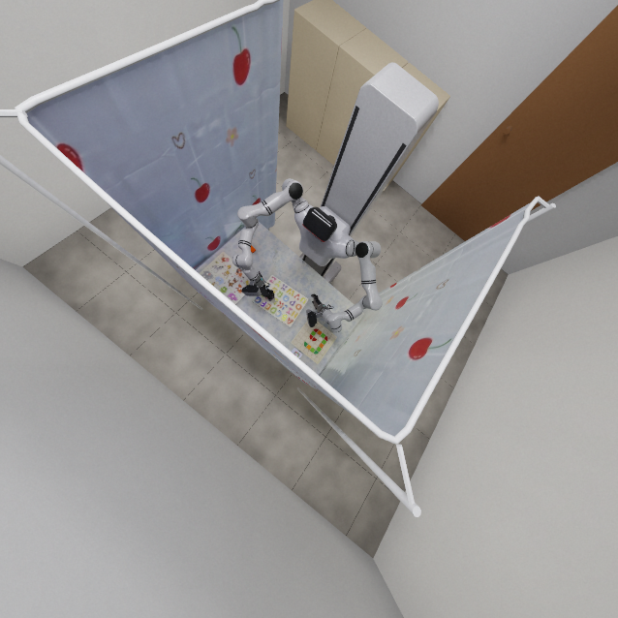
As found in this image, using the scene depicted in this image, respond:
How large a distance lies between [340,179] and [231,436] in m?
2.039

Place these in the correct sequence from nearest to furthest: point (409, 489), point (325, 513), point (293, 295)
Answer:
1. point (409, 489)
2. point (293, 295)
3. point (325, 513)

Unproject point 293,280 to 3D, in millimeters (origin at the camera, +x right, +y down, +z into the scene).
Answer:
(-113, -199, 1420)

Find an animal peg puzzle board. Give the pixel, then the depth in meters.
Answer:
(213, 284), 1.309 meters

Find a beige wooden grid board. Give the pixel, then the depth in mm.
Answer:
(305, 334), 1347 mm

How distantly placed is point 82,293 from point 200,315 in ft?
3.244

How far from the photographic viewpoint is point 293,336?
4.371 feet

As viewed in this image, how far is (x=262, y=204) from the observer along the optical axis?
3.201ft

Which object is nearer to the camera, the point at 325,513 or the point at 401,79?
the point at 401,79

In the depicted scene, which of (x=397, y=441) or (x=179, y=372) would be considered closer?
(x=397, y=441)

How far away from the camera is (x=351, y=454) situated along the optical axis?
1.922 metres

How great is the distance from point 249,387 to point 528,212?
6.633 feet

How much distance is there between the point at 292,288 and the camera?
1399 mm

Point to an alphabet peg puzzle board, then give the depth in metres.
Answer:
(262, 302), 1.343 metres

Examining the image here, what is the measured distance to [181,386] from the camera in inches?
70.68

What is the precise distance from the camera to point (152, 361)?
1.798 meters

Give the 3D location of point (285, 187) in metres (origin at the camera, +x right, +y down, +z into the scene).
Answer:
(-0.115, -0.578, 0.982)

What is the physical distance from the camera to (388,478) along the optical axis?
0.469m

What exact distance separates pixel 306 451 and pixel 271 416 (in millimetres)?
444

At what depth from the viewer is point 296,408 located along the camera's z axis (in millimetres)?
1927
